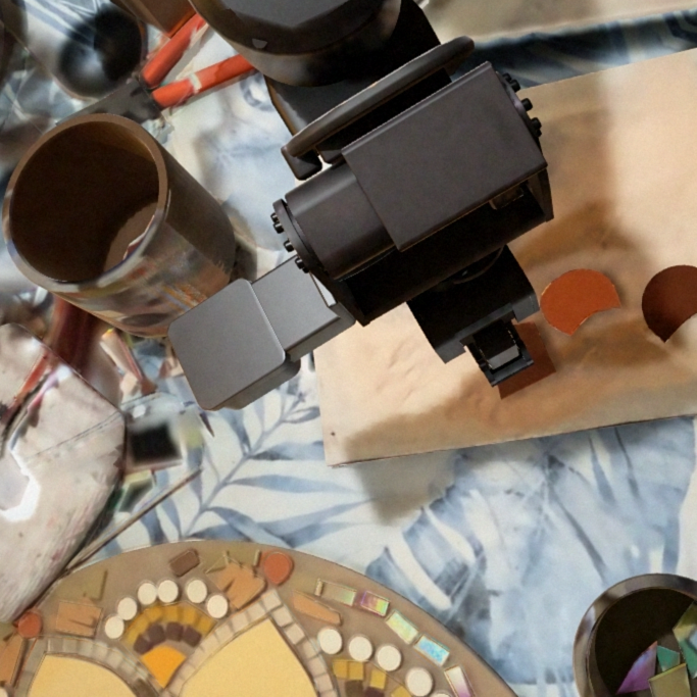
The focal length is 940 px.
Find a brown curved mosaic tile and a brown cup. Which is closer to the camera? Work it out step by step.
Brown curved mosaic tile: pixel (660, 293), depth ≈ 54.9 cm
Brown cup: pixel (78, 185), depth ≈ 62.7 cm
Depths: 54.9 < 62.7
Closer to the camera: brown curved mosaic tile
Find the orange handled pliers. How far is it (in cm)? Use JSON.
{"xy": [127, 99], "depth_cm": 68.6}
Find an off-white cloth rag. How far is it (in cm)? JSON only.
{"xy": [35, 503], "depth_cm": 62.4}
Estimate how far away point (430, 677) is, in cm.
53.8
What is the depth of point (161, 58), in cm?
68.8
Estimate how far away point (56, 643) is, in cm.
60.9
